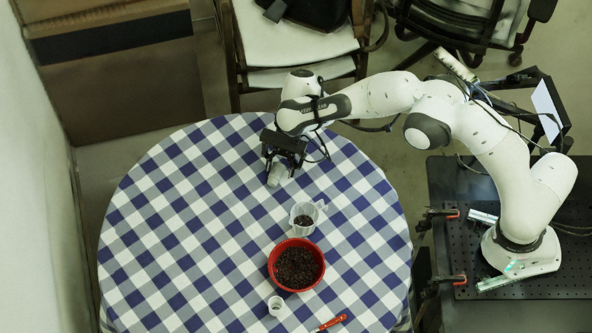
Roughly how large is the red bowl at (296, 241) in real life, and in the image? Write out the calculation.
Physical size: about 16.2 cm
Edges: (267, 265), (325, 265)
Size in the image = 325 - 267 = 58 px
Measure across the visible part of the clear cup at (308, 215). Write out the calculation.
Physical size: about 8.5 cm
Edges: (293, 205), (317, 221)
Size in the image = sqrt((317 - 293)^2 + (221 - 205)^2) = 29 px
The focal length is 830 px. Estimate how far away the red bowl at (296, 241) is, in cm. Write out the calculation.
Distance = focal length * physical size / size in the image = 830 * 16.2 / 58 = 231.8 cm
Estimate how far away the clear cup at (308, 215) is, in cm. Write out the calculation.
Distance = focal length * physical size / size in the image = 830 * 8.5 / 29 = 243.3 cm
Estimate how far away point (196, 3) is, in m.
3.49
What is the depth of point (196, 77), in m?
3.19
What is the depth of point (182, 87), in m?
3.22
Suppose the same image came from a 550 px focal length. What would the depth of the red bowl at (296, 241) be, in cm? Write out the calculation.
Distance = focal length * physical size / size in the image = 550 * 16.2 / 58 = 153.6 cm
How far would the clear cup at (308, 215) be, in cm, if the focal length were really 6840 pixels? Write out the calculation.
Distance = focal length * physical size / size in the image = 6840 * 8.5 / 29 = 2004.8 cm
